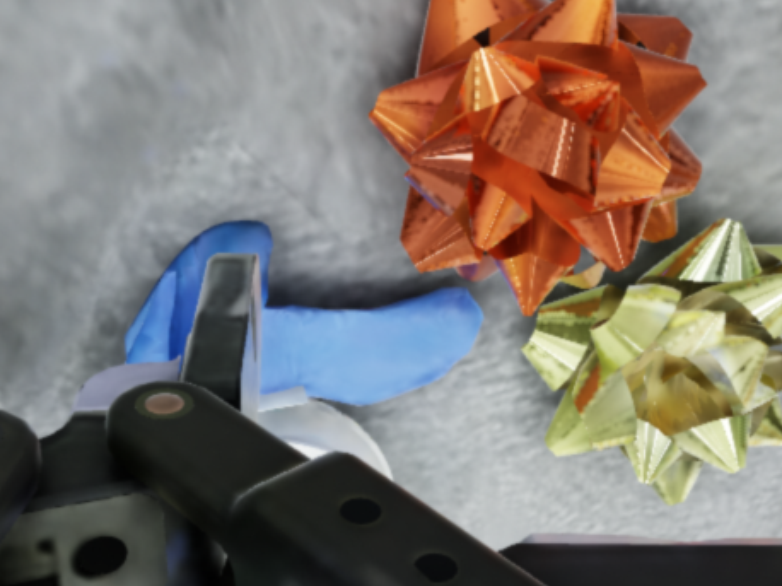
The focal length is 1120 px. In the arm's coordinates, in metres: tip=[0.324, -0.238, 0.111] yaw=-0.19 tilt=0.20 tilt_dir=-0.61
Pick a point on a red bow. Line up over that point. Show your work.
Red bow: pixel (490, 137)
Where the gripper would land: (449, 134)
Offset right in the picture ≈ 0.004 m
Offset up in the picture ≈ 0.005 m
Picture right, in the arm's axes = (cos(yaw), sin(yaw)) = (cos(-0.19), sin(-0.19)) = (0.982, -0.189)
Picture up, in the arm's axes = (-sin(yaw), cos(yaw)) = (0.189, 0.982)
Move = offset right · picture right + offset up · picture up = 0.004 · (0.982, -0.189) + 0.005 · (0.189, 0.982) = (0.005, 0.004) m
Goal = tip + move = (0.324, -0.238) + (0.005, 0.004) = (0.329, -0.234) m
Distance to move = √(0.005² + 0.004²) = 0.006 m
Lined up before moving (within 0.02 m)? 0.006 < 0.02, so yes
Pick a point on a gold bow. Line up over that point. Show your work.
Gold bow: pixel (697, 316)
Where the gripper would land: (449, 134)
Offset right in the picture ≈ 0.052 m
Offset up in the picture ≈ -0.036 m
Picture right, in the arm's axes = (cos(yaw), sin(yaw)) = (cos(-0.19), sin(-0.19)) = (0.982, -0.189)
Picture up, in the arm's axes = (-sin(yaw), cos(yaw)) = (0.189, 0.982)
Move = offset right · picture right + offset up · picture up = 0.052 · (0.982, -0.189) + (-0.036) · (0.189, 0.982) = (0.044, -0.045) m
Goal = tip + move = (0.324, -0.238) + (0.044, -0.045) = (0.368, -0.283) m
Distance to move = √(0.044² + (-0.045)²) = 0.063 m
Lined up before moving (within 0.02 m)? 0.063 ≥ 0.02, so no
